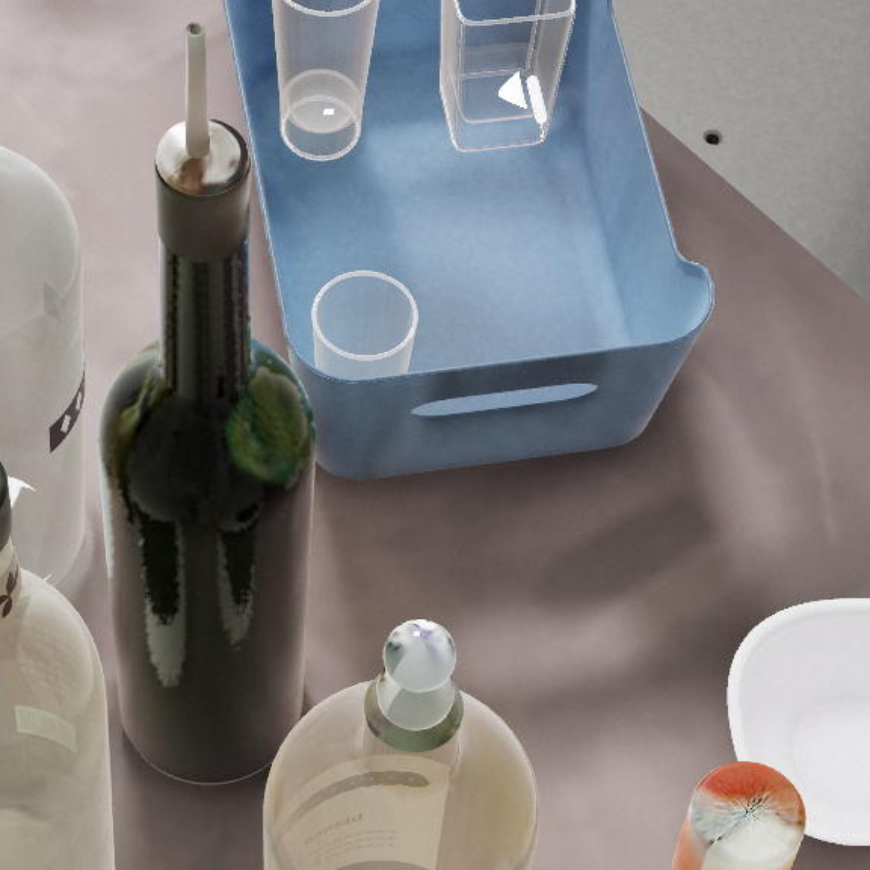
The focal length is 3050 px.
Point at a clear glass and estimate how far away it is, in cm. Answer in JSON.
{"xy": [307, 40], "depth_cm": 121.6}
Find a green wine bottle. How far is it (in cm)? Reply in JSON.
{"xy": [240, 624], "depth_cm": 103.1}
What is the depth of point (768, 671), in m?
1.159
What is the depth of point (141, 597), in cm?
102.5
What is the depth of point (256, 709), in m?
1.092
